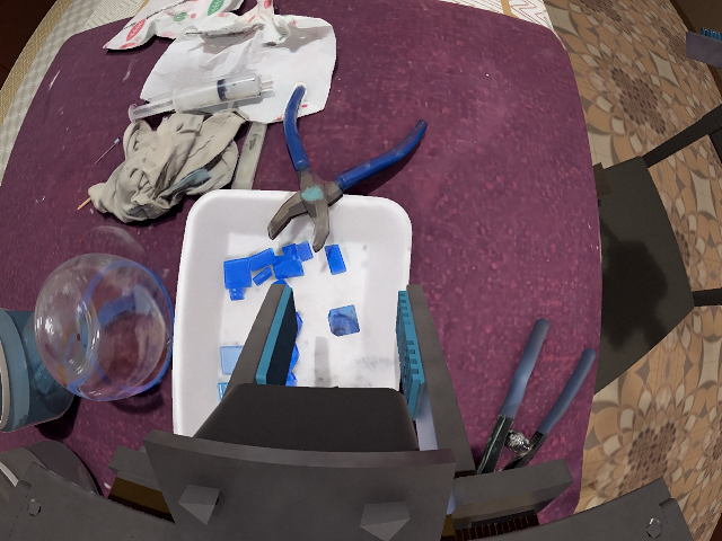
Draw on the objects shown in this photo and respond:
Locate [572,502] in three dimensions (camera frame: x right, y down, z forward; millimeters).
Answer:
(192, 211, 202)

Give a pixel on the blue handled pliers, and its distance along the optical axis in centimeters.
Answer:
(310, 194), 20.4 centimeters

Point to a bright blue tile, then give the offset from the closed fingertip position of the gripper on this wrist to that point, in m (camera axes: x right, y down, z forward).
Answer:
(238, 277), offset (-0.080, -0.010, 0.091)

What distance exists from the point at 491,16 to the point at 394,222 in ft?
0.912

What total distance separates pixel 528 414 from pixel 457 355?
8.0cm

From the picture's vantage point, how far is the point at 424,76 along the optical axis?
9.86 inches

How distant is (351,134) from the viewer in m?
0.243

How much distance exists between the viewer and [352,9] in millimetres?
263

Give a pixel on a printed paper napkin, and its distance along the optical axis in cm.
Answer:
(148,25), 24.7 cm

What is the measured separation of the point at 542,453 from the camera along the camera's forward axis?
210 mm

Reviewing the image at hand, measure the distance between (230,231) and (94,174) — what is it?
0.184 m

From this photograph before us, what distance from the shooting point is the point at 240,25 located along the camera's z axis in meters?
0.225

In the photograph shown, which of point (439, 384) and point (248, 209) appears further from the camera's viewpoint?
point (248, 209)

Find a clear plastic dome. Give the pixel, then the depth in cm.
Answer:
(125, 306), 17.3 cm

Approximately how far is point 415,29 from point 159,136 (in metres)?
0.254

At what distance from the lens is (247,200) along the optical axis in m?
0.215

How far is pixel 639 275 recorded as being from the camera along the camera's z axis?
0.559 m

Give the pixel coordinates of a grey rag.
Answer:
(158, 169)

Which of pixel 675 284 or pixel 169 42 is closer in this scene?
pixel 169 42

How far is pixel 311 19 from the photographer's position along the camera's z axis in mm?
235

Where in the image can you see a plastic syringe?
(241,89)

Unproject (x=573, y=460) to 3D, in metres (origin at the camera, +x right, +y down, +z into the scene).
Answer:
(0.183, 0.163, 0.208)

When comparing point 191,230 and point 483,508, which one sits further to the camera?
point 191,230
